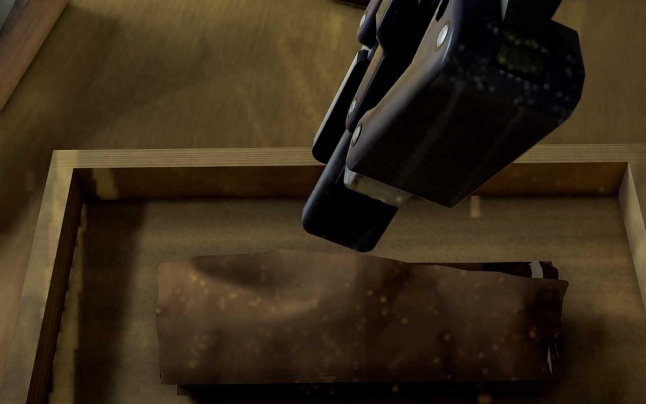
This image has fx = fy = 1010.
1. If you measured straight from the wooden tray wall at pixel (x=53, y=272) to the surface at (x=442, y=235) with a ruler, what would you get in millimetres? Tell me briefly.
They're about 126 millimetres apart.
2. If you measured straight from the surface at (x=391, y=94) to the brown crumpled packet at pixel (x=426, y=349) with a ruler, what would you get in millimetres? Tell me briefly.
They're about 107 millimetres apart.
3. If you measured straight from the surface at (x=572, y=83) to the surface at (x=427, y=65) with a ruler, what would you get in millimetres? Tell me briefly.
They're about 26 millimetres apart.
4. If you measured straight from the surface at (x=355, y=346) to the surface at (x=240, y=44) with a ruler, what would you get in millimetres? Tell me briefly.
They're about 163 millimetres apart.
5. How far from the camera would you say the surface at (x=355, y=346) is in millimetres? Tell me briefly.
I'd estimate 290 millimetres.
